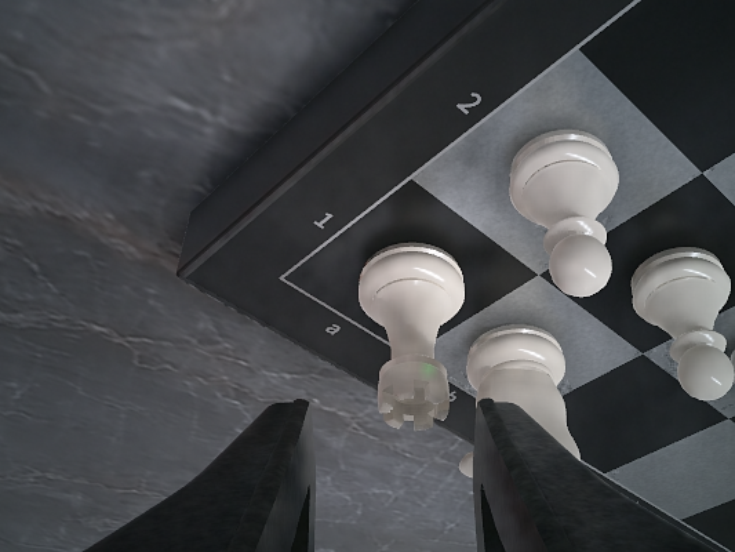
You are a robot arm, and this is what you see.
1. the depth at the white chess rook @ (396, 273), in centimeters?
14.0 cm.
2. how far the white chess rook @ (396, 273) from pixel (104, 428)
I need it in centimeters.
11.3 cm.
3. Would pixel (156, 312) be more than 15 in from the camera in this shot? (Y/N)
N.
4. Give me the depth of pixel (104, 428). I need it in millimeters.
218 mm.
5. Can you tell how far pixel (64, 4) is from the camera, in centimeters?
13.2 cm.
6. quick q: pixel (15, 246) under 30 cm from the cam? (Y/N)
Y.
